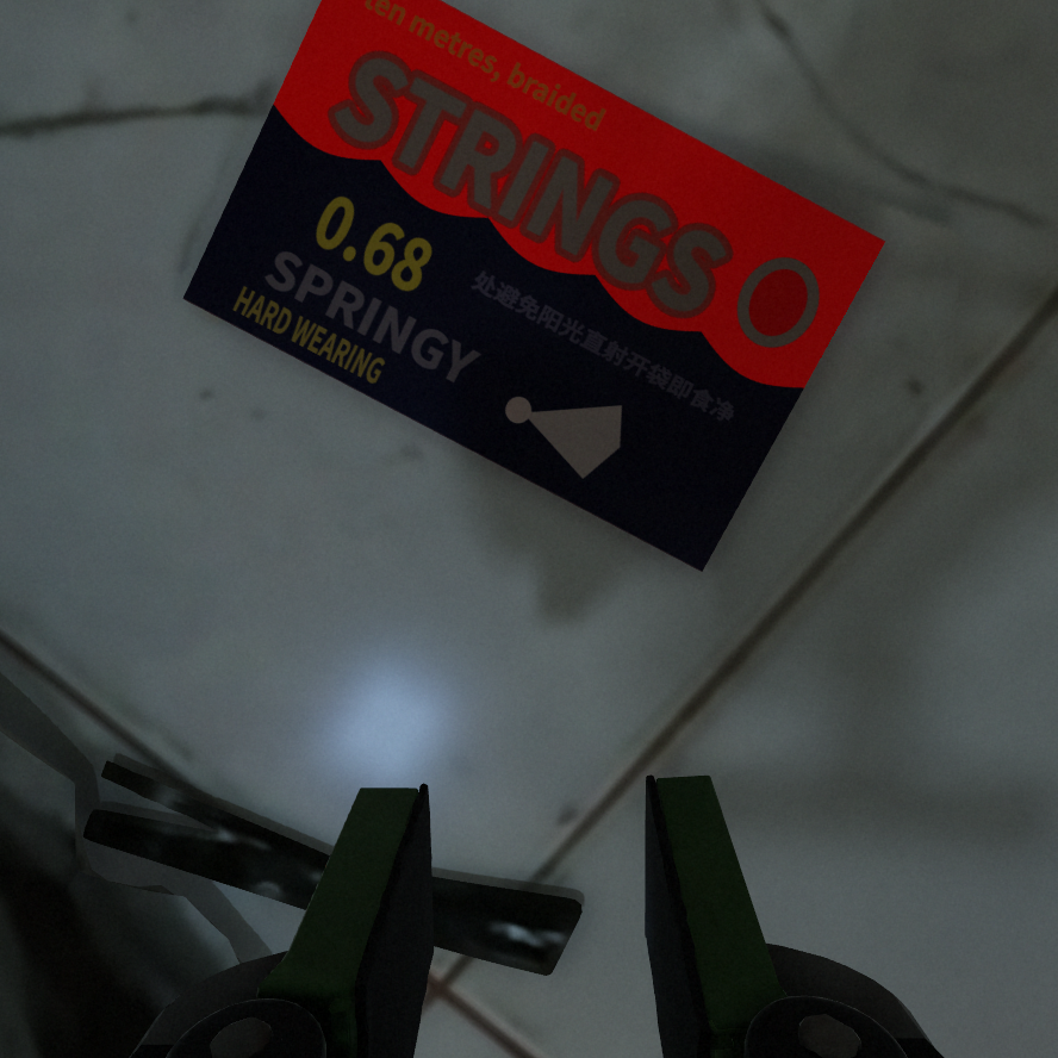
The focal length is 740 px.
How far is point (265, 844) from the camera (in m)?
0.175
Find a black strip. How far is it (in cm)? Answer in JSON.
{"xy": [229, 858], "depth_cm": 17.5}
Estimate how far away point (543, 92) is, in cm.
15.8
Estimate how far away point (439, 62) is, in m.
0.157
